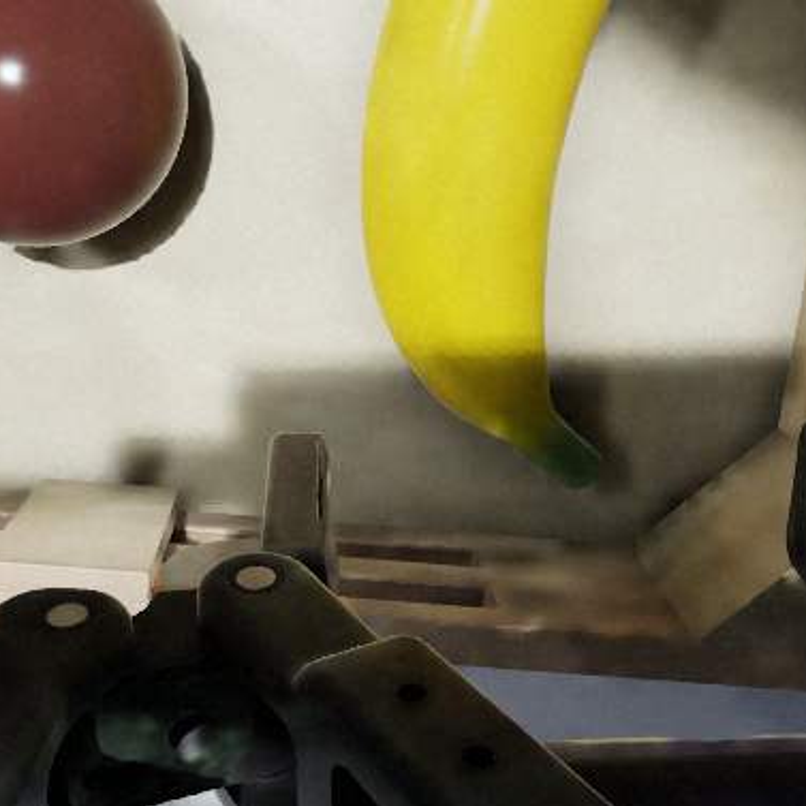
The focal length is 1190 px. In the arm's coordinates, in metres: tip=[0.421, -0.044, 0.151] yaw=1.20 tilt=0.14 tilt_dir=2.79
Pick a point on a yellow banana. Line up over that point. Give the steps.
Yellow banana: pixel (439, 261)
Going straight down, the gripper lands at: (494, 377)
Gap right in the picture: about -0.011 m
Gap up in the picture: about 0.023 m
Picture right, in the arm's axes = (cos(yaw), sin(yaw)) = (cos(1.20), sin(1.20)) = (0.362, 0.932)
Picture up, in the arm's axes = (-sin(yaw), cos(yaw)) = (-0.932, 0.362)
Move = gap right * picture right + gap up * picture up = -0.011 * (0.362, 0.932) + 0.023 * (-0.932, 0.362) = (-0.025, -0.002) m
Goal = tip + move = (0.421, -0.044) + (-0.025, -0.002) = (0.396, -0.046) m
Length of the move = sqrt((-0.025)^2 + (-0.002)^2) = 0.025 m
Already lined up (within 0.02 m)? 0.025 >= 0.02, so no
